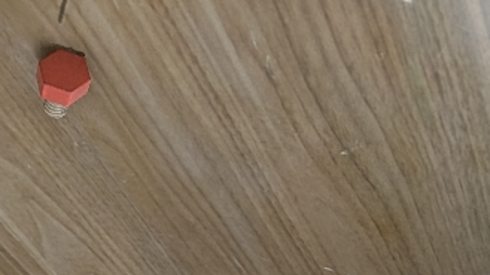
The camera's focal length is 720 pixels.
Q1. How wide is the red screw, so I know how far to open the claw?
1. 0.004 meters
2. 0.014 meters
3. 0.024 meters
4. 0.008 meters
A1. 3.

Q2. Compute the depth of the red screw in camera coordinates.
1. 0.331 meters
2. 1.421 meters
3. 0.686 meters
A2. 1.

